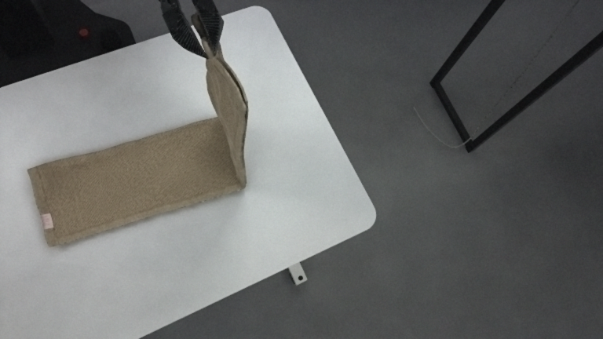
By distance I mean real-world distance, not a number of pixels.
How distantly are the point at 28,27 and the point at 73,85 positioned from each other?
58.6cm

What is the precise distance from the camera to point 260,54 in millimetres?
1162

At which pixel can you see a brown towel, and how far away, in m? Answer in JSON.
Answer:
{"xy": [81, 188], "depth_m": 0.999}

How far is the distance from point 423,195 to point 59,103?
1.34m

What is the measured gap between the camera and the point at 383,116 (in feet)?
6.67

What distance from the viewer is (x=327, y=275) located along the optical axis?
5.887 ft

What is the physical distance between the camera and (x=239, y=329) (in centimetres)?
169.7

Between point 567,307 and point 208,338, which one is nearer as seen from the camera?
point 208,338

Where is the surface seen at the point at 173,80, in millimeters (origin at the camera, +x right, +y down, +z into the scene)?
(-282, -197, 1113)

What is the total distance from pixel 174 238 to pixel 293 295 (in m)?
0.85

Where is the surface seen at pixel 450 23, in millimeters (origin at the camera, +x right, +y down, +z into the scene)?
(658, -648, 2228)

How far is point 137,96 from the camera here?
3.574 feet

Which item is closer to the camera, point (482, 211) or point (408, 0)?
point (482, 211)

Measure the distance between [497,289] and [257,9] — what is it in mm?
1341

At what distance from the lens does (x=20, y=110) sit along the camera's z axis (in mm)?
1047

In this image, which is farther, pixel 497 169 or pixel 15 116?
pixel 497 169

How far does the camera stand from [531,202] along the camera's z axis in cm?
199.1

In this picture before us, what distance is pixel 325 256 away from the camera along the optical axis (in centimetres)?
181.6
